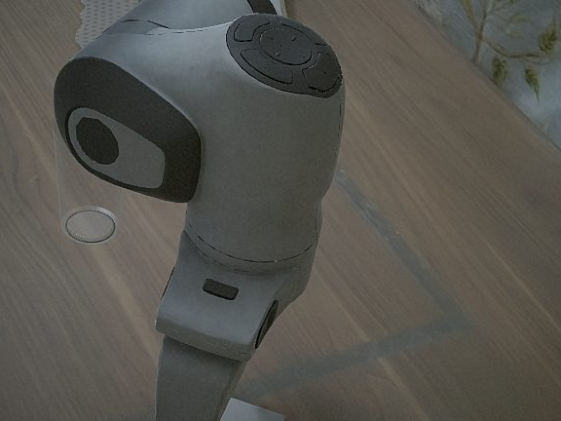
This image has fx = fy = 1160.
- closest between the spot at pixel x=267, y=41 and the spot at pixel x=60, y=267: spot at pixel x=267, y=41
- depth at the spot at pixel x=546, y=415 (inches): 37.3
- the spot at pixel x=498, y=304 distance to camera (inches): 40.9
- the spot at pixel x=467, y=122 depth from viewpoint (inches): 49.0
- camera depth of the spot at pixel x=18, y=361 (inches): 35.9
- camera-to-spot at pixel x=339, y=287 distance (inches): 40.4
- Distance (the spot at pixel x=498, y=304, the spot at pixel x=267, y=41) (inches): 18.1
